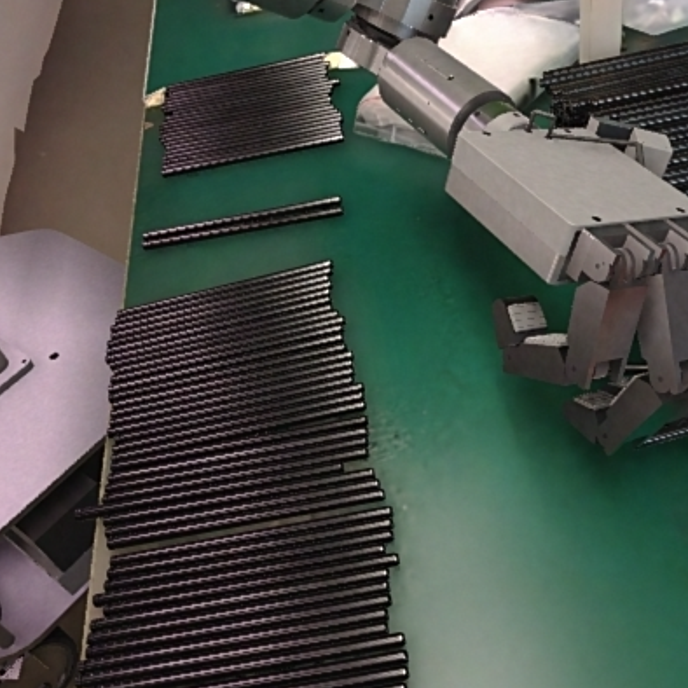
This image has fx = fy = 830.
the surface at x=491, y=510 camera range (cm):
49
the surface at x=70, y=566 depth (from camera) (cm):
102
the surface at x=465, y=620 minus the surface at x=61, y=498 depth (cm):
-56
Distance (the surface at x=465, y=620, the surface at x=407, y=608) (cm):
3
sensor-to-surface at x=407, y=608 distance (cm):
45
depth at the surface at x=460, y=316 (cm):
60
